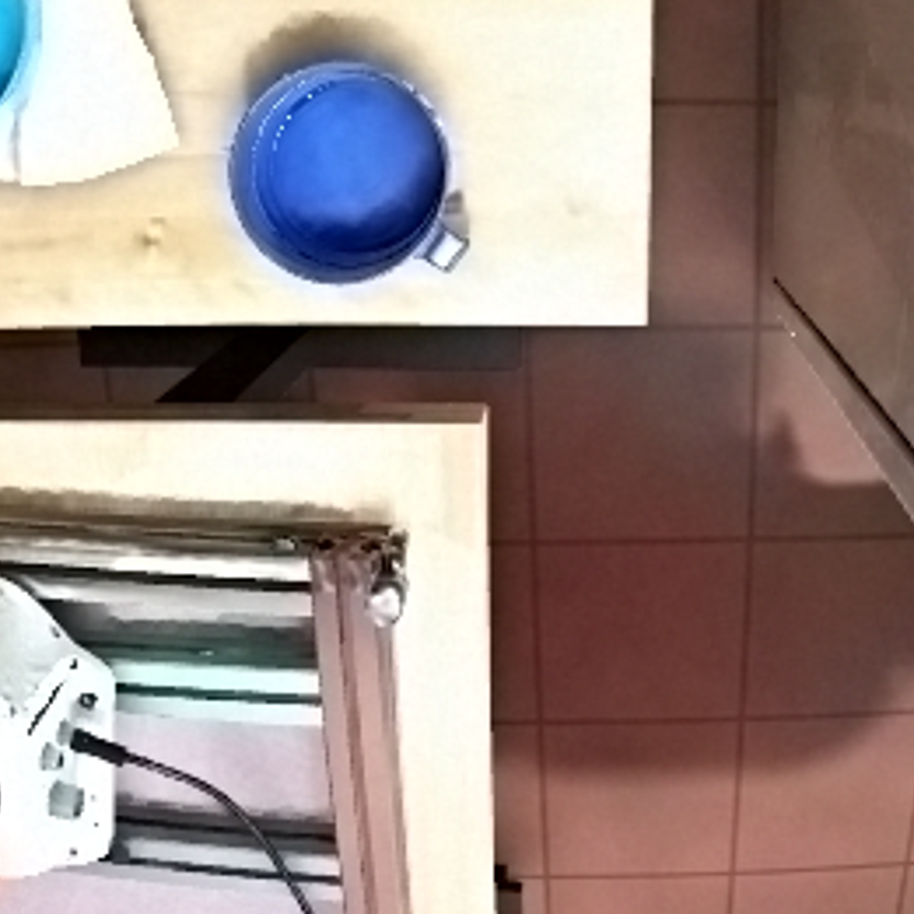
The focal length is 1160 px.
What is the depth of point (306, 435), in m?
0.676
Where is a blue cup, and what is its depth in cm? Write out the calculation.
Location: (334, 162)
Edges: (318, 63), (362, 283)
Size in the image = sqrt((362 - 318)^2 + (283 - 63)^2) = 224 px
Actual size ≈ 10.9 cm
Distance from the camera = focal length * actual size / size in the image = 1160 * 10.9 / 224 = 56.4 cm
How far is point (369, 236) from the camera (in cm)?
58.2
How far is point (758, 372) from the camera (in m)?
1.540
